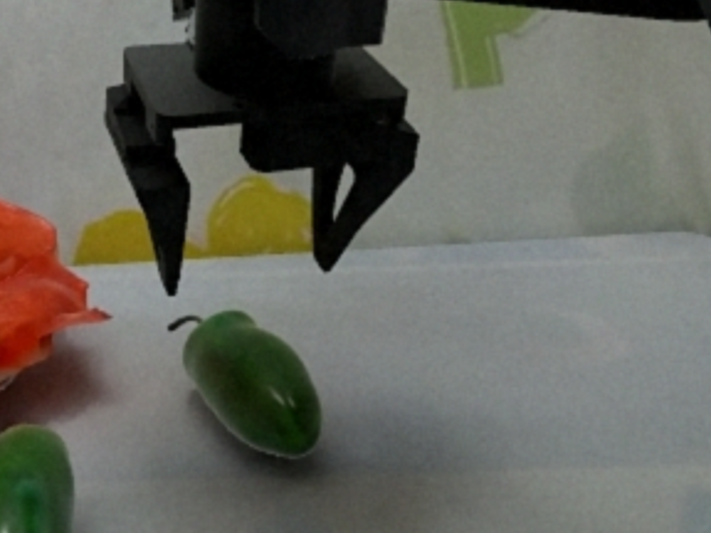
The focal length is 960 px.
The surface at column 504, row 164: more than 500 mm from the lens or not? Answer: yes
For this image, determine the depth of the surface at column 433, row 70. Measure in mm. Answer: 746
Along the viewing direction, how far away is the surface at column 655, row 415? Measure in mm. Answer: 449
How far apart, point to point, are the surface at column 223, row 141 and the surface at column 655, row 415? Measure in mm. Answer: 401
